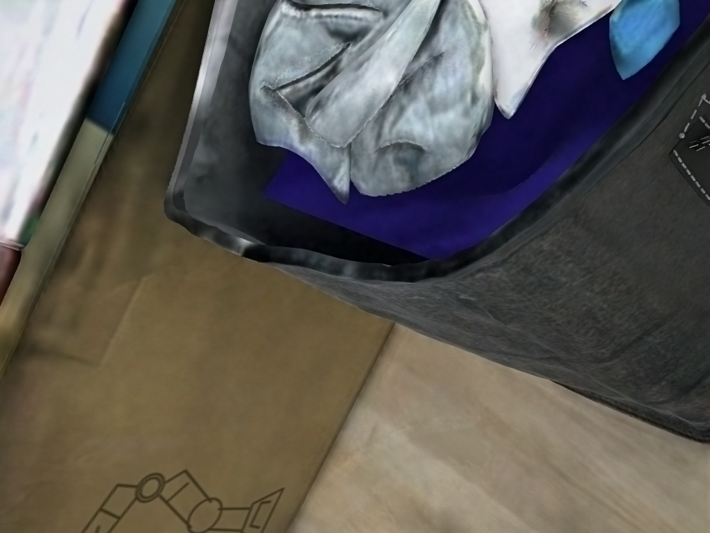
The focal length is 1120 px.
Please tell me whether pixel (x=247, y=502) or pixel (x=664, y=258) is farther from the camera.

Pixel (x=247, y=502).

Say which is more distant from the camera: pixel (x=40, y=70) or pixel (x=663, y=94).

Pixel (x=40, y=70).

Between pixel (x=663, y=94) and pixel (x=114, y=21), what's the distance?

12.8 inches.

Find which of pixel (x=114, y=21) and pixel (x=464, y=255) lies farther from the camera.

Pixel (x=114, y=21).

Estimate the true distance between pixel (x=247, y=502) and pixel (x=402, y=369).

6.2 inches.

how far between pixel (x=664, y=258) and pixel (x=464, y=255)

4.4 inches.

